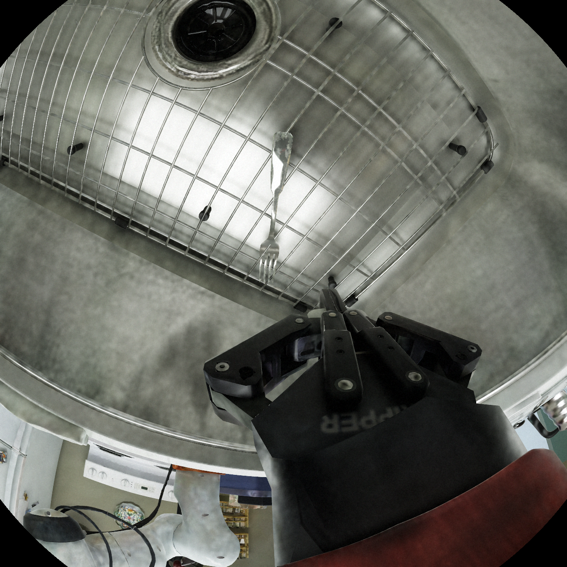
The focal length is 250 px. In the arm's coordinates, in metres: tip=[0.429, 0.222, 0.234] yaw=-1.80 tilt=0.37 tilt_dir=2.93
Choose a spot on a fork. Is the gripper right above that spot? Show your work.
Fork: at (285, 138)
Spot straight below the gripper: (307, 213)
Gap right in the image: about -0.027 m
Gap up in the image: about 0.090 m
Image right, in the arm's axes = (cos(yaw), sin(yaw)) = (cos(-1.80), sin(-1.80)) = (-0.227, -0.974)
Image up, in the arm's axes = (-sin(yaw), cos(yaw)) = (0.974, -0.227)
Move = gap right * image right + gap up * image up = -0.027 * (-0.227, -0.974) + 0.090 * (0.974, -0.227) = (0.094, 0.006) m
Goal = tip + move = (0.429, 0.222) + (0.094, 0.006) = (0.523, 0.228) m
Distance to move = sqrt(0.094^2 + 0.006^2) = 0.094 m
Lined up (within 0.02 m)? 0.094 >= 0.02, so no
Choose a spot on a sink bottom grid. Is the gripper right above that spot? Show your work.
Sink bottom grid: at (332, 25)
Spot straight below the gripper: (307, 213)
Gap right in the image: about 0.013 m
Gap up in the image: about 0.205 m
Image right, in the arm's axes = (cos(yaw), sin(yaw)) = (cos(-1.80), sin(-1.80)) = (-0.227, -0.974)
Image up, in the arm's axes = (-sin(yaw), cos(yaw)) = (0.974, -0.227)
Move = gap right * image right + gap up * image up = 0.013 * (-0.227, -0.974) + 0.205 * (0.974, -0.227) = (0.197, -0.059) m
Goal = tip + move = (0.429, 0.222) + (0.197, -0.059) = (0.626, 0.163) m
Distance to move = sqrt(0.197^2 + (-0.059)^2) = 0.206 m
Lined up (within 0.02 m)? 0.206 >= 0.02, so no
